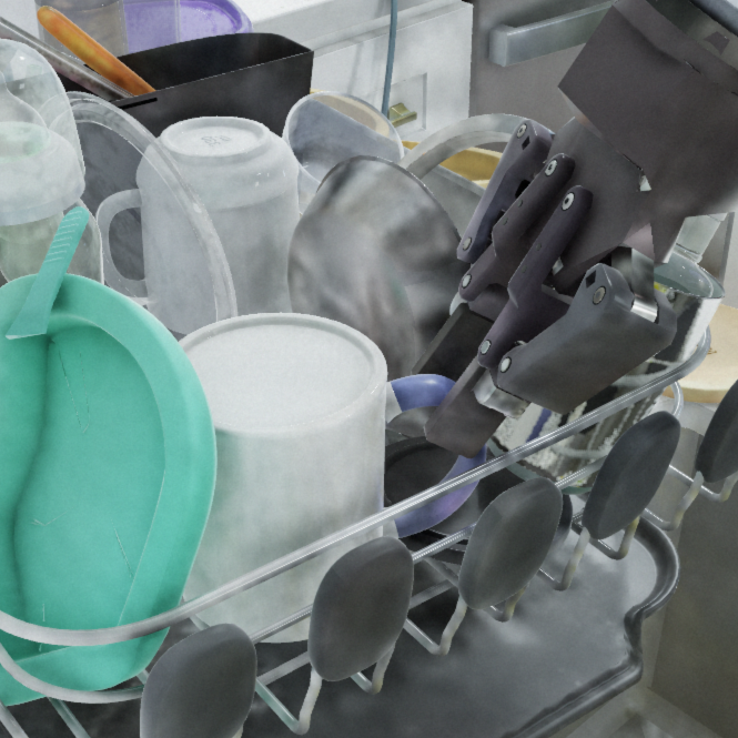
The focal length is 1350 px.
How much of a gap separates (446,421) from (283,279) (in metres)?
0.214

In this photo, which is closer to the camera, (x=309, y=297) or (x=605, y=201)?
(x=605, y=201)

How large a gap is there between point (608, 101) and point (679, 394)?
0.190m

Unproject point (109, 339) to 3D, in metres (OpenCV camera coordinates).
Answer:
(-0.093, -0.011, 0.482)

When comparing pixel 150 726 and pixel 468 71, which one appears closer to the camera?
pixel 150 726

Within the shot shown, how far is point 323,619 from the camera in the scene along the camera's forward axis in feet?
1.370

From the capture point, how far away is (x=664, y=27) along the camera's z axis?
0.407m

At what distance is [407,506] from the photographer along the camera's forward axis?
463 millimetres

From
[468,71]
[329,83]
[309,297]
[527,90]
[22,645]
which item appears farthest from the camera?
[527,90]

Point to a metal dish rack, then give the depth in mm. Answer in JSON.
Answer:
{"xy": [523, 521], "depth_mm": 449}

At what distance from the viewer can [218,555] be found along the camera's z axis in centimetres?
48.0

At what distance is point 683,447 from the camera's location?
0.758 m

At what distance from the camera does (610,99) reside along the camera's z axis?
1.387 ft

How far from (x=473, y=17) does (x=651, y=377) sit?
1080 mm

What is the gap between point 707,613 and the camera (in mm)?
790

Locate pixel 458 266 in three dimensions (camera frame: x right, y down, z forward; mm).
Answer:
(37, -42, 559)

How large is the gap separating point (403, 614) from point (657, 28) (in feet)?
0.663

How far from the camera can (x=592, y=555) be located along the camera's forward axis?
2.043ft
